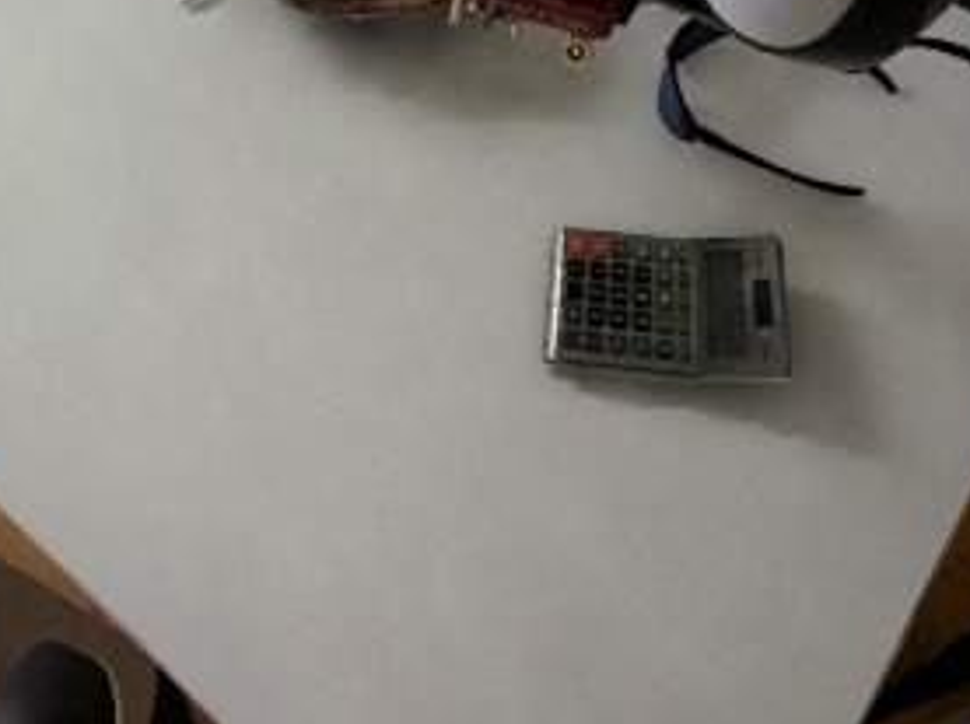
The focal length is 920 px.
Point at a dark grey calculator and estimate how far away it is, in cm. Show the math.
Location: (677, 309)
Opposite edges: (546, 303), (787, 311)
Size in the image = √((787 − 546)² + (311 − 303)²) = 241 px
Physical size ≈ 14.5 cm
Depth = focal length × physical size / size in the image = 920 × 14.5 / 241 = 55.4 cm
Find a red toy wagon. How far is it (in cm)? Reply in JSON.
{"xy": [530, 1], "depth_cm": 59.1}
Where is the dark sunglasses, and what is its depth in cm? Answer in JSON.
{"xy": [681, 120], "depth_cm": 64.5}
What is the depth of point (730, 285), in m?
0.581
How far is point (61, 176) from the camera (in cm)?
65.9
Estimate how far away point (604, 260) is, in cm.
59.9
